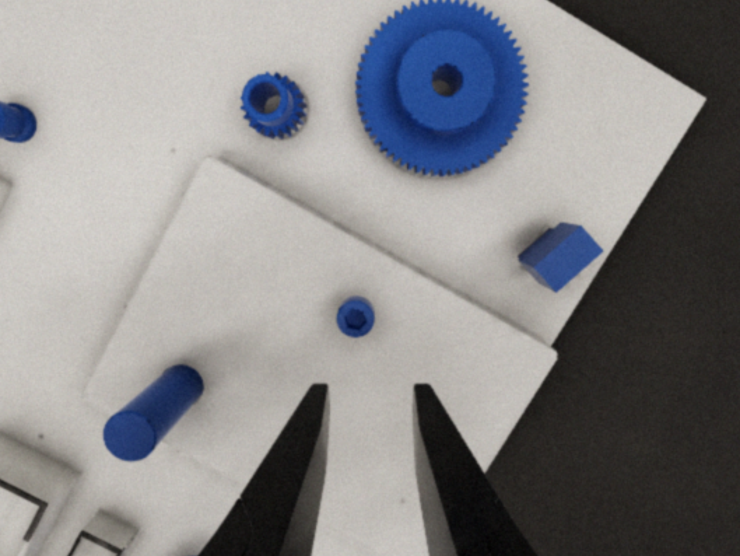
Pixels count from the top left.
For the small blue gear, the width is 0.9 inches.
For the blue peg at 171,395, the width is 0.6 inches.
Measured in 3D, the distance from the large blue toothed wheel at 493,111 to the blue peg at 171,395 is 5.9 inches.
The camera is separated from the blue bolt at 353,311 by 6.2 inches.
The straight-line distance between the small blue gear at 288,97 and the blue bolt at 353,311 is 3.0 inches.
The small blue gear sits 6.0 inches from the camera.
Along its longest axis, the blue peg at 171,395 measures 1.5 inches.
